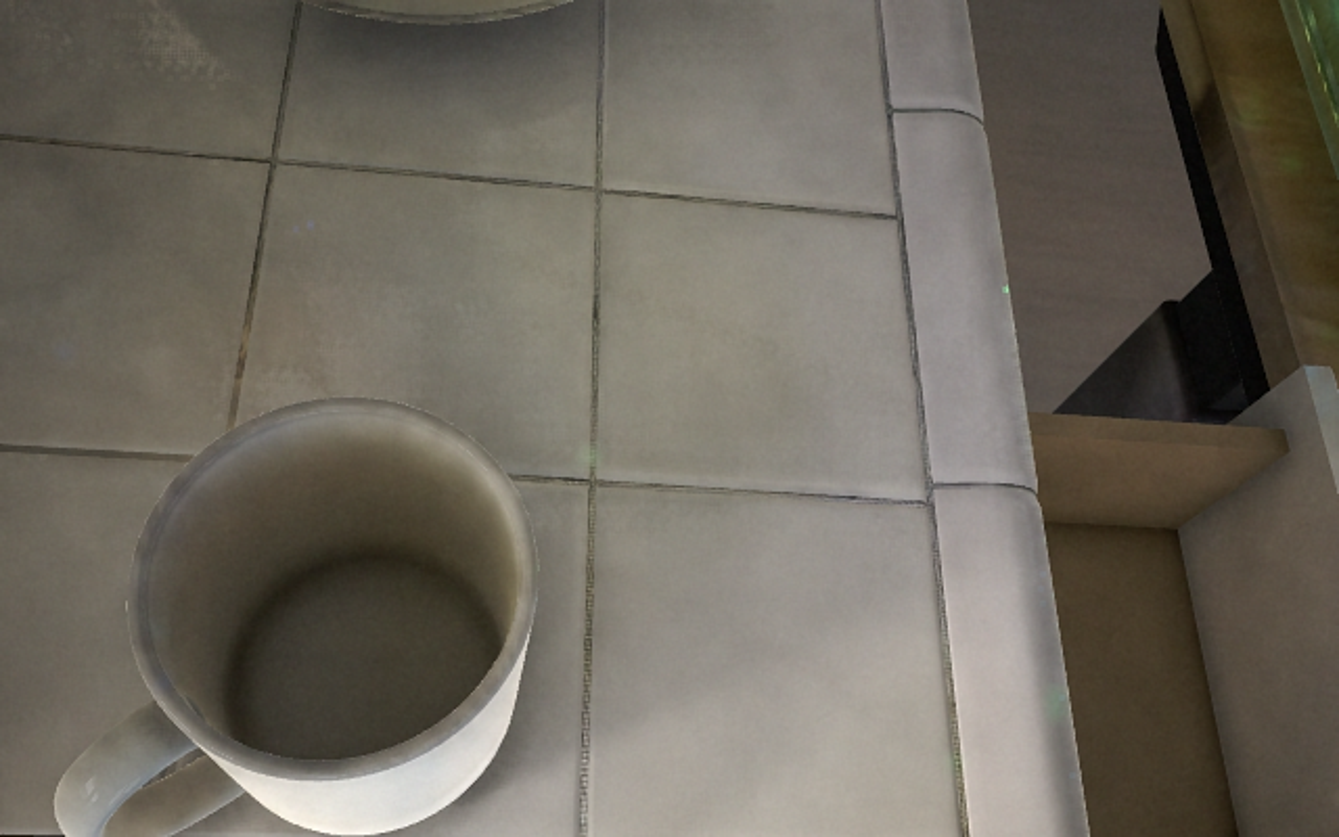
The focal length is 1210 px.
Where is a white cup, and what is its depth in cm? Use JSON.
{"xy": [281, 582], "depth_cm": 33.9}
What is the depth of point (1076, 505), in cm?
59.6
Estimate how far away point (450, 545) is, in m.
0.33
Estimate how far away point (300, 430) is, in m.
0.27
